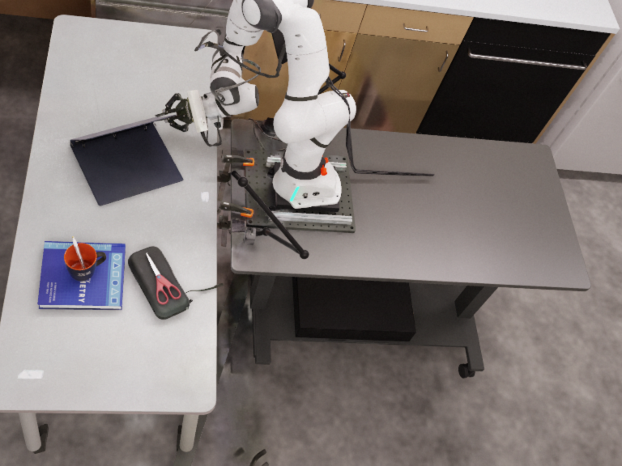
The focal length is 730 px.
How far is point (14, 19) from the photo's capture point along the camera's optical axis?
365.1 centimetres

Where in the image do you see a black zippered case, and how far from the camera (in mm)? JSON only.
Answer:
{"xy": [146, 275], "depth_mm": 2132}

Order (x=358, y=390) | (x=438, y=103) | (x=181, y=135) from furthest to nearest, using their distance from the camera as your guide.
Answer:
(x=438, y=103), (x=358, y=390), (x=181, y=135)

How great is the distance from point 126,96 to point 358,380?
143.8 cm

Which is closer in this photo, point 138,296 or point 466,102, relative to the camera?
point 138,296

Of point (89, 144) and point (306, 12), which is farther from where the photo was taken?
point (89, 144)

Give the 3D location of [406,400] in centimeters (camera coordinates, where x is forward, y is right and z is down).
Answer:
(297.7, 38.9, 68.3)

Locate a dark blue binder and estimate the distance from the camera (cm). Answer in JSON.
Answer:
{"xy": [123, 154], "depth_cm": 241.0}

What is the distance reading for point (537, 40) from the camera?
3165mm

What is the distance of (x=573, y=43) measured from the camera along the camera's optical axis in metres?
3.19

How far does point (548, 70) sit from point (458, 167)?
3.362 feet

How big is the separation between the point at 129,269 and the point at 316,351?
42.01 inches

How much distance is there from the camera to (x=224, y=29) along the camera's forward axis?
3002 mm

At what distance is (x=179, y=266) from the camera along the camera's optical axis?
223.4 cm

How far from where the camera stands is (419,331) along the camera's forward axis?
3054 millimetres

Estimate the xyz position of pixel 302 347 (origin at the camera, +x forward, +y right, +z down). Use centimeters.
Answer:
(300.7, -3.6, 47.3)

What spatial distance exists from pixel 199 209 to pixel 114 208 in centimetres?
27.0

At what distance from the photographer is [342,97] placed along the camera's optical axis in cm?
206.0

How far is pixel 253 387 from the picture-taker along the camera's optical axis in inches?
113.00
